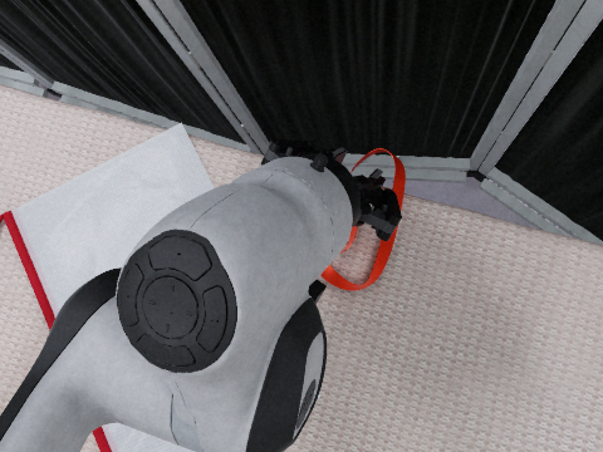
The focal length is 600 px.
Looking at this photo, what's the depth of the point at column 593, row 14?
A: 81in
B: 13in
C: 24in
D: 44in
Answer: C
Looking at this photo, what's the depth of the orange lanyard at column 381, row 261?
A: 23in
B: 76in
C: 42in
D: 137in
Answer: A
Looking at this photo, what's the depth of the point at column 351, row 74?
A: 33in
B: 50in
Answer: A
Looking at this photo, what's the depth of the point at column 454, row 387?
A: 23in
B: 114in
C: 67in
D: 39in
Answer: A
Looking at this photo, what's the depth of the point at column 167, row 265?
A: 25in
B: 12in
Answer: B
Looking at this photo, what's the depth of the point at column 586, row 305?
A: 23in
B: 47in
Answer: A
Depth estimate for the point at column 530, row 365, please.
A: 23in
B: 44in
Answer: A
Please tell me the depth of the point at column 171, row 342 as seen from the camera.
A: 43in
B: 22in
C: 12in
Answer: C
